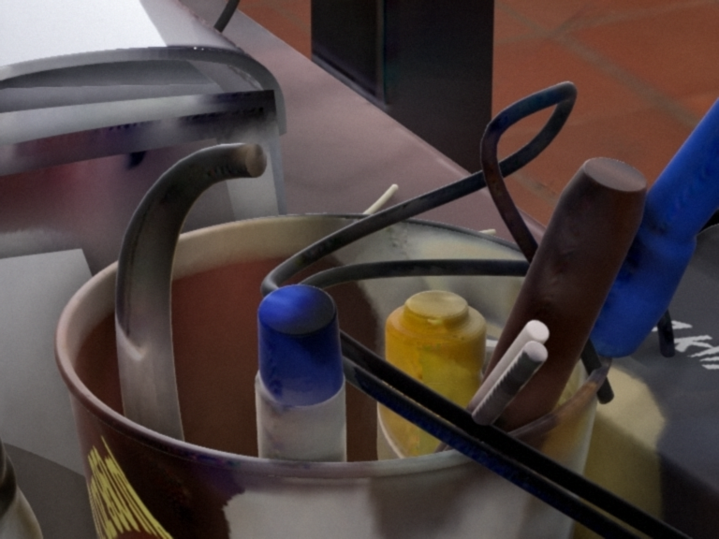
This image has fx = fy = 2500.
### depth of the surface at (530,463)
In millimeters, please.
519 millimetres

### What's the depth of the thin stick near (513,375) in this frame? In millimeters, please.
509 millimetres

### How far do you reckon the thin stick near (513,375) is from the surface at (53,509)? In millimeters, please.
183 millimetres

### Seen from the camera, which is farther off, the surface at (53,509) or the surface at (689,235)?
the surface at (53,509)

